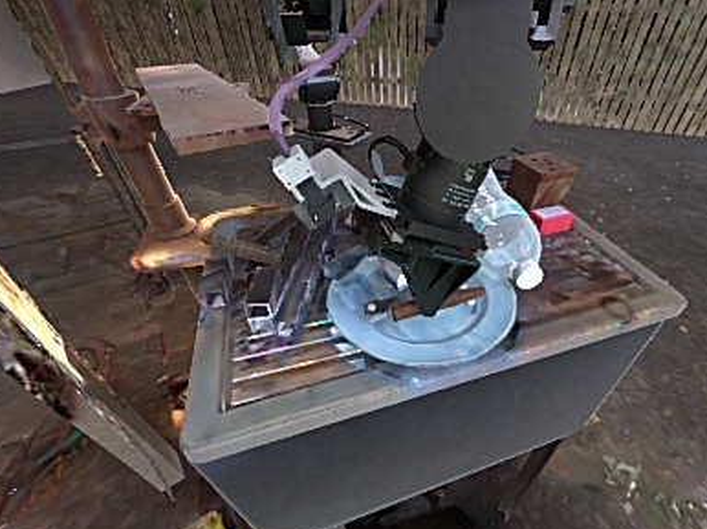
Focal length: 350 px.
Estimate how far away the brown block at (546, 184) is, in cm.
52.5
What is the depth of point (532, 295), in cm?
42.4
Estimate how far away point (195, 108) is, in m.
0.471
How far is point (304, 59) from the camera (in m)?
0.781
